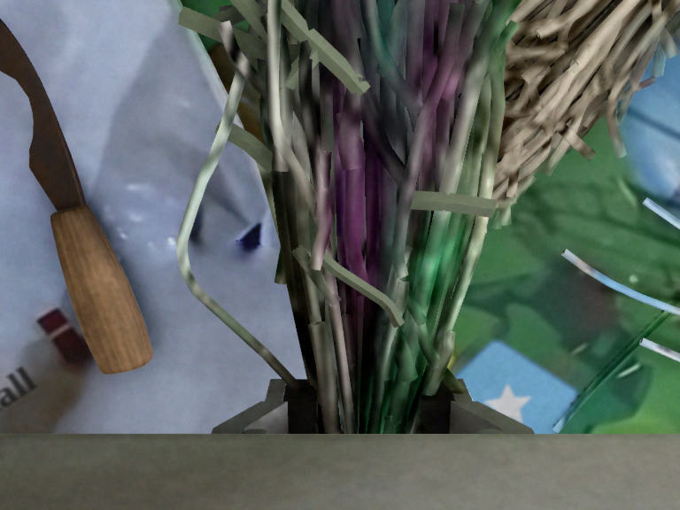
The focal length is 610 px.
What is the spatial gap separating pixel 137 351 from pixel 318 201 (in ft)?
0.552

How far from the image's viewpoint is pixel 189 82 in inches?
9.95

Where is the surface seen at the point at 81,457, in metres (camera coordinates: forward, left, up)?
(0.126, 0.053, -0.042)

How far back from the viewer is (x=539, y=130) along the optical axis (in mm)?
242

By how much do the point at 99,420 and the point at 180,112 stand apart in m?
0.162

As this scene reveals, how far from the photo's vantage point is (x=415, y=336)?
167 mm

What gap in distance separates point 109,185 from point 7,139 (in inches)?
1.77

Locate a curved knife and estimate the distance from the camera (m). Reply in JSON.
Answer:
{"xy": [112, 338], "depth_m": 0.273}

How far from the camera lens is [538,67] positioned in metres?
0.225

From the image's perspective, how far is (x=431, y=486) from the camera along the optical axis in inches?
4.59

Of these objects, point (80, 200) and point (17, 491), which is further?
point (80, 200)

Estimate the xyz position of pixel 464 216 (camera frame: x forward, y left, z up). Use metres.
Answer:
(0.165, -0.034, 0.010)

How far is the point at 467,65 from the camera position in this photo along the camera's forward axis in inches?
6.03

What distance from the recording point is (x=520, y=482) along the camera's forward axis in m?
0.118

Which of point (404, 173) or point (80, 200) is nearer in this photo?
point (404, 173)

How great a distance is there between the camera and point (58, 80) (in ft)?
0.826

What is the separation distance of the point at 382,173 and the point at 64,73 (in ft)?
0.547

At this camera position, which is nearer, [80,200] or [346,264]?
[346,264]
